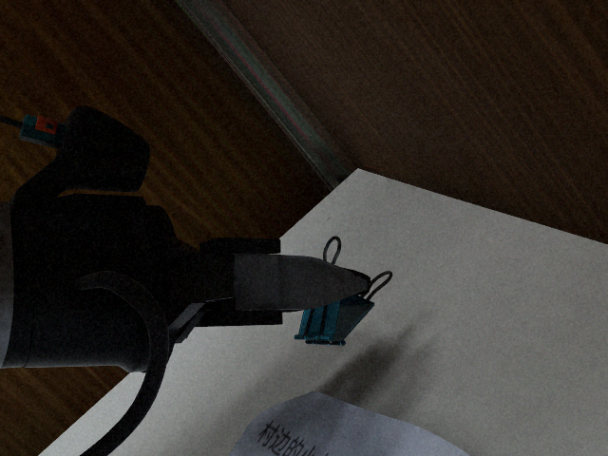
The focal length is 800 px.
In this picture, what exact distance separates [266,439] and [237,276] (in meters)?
0.14

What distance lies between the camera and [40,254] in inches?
12.81

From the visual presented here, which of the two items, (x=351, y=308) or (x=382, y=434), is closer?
(x=382, y=434)

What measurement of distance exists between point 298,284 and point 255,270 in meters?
0.03

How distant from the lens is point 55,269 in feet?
1.07

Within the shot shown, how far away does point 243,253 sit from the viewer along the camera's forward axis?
35.6cm

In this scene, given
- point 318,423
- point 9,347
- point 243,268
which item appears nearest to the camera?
point 9,347

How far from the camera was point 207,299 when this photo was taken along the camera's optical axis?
312mm

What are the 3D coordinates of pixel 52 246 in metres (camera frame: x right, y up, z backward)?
(-0.103, -0.008, -0.329)

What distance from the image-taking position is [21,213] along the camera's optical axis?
13.34 inches

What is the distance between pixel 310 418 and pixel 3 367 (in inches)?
6.42

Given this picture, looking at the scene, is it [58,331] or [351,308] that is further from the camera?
[351,308]

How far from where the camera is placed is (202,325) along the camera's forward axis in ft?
1.18

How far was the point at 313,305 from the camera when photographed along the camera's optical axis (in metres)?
0.37

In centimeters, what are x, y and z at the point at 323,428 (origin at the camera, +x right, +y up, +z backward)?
(1.0, -10.3, -40.9)

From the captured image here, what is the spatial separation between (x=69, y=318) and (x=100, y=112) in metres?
0.10

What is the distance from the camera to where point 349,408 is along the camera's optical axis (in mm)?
400
